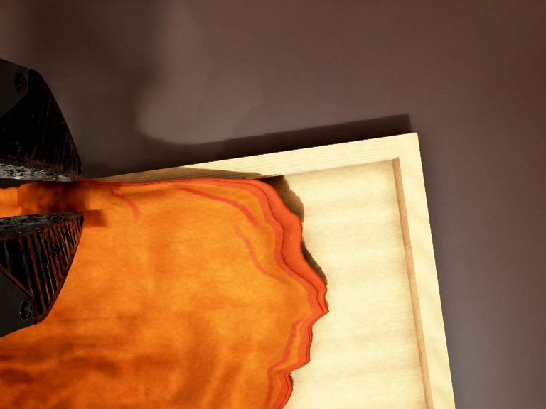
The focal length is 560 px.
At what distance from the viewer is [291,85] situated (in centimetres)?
24.1

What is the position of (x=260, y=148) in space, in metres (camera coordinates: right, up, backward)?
(-0.005, 0.024, -0.241)

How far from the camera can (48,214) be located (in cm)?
18.2

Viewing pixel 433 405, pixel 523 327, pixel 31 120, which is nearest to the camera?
pixel 31 120

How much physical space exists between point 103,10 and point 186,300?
0.428 feet

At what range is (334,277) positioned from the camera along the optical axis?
0.233m

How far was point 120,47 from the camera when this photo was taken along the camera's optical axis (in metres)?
0.244

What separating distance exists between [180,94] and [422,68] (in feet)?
0.342

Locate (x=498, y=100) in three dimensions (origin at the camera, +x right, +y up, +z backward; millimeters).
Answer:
(95, 44, -236)

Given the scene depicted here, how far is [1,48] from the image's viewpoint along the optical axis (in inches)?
9.70

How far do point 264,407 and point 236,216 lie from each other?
8.0 cm

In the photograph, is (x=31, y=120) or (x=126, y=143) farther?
(x=126, y=143)

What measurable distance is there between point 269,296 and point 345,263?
35mm

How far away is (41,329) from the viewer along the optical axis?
0.756ft

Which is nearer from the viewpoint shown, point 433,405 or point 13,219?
point 13,219

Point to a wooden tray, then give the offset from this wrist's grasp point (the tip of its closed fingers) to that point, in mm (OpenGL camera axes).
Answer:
(427, 335), offset (130, -53, -17)

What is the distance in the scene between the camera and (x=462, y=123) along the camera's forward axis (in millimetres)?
237

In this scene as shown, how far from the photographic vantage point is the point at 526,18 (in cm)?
23.6
